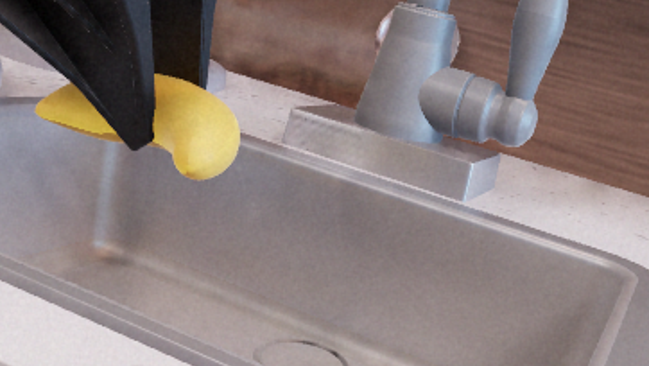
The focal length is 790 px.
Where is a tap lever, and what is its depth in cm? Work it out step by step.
Position in the image: (529, 27)
Edges: (512, 30), (559, 42)
Apparent size = sqrt((559 - 512)**2 + (42 - 30)**2) = 49 px
Real size ~ 2.1 cm
Distance = focal length * real size / apparent size = 790 * 2.1 / 49 = 33.9 cm
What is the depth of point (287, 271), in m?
0.34
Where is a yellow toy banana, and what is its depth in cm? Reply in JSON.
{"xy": [216, 140], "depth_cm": 24.0}
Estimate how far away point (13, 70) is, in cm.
38.2
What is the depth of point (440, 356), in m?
0.32
